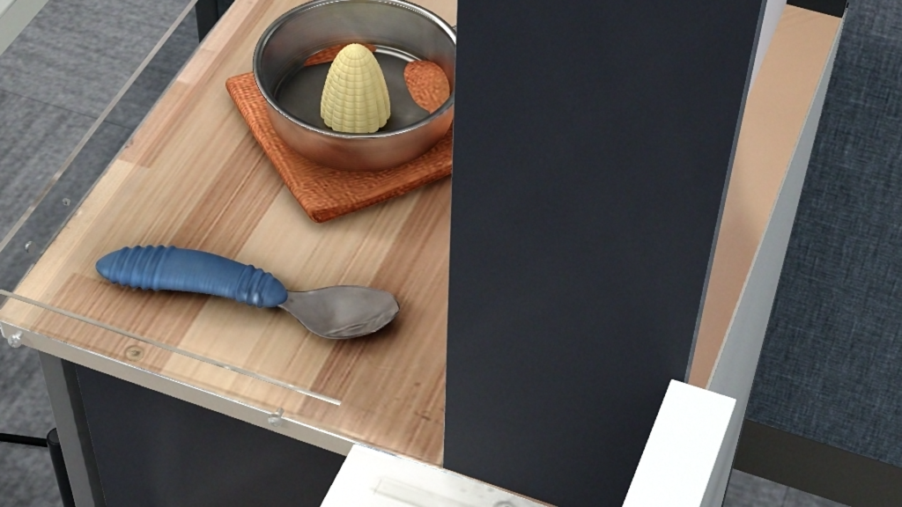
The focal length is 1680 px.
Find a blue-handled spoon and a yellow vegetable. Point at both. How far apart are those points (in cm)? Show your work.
Blue-handled spoon: pixel (353, 301), depth ≈ 70.2 cm
Yellow vegetable: pixel (351, 103), depth ≈ 74.5 cm
Offset across the image ≈ 8.7 cm
Depth offset = 74.5 - 70.2 = 4.3 cm
Distance = sqrt(offset across the image^2 + depth offset^2) = sqrt(8.7^2 + 4.3^2) = 9.7 cm
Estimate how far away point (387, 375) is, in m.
0.680
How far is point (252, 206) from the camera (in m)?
0.742
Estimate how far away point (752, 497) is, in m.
1.366
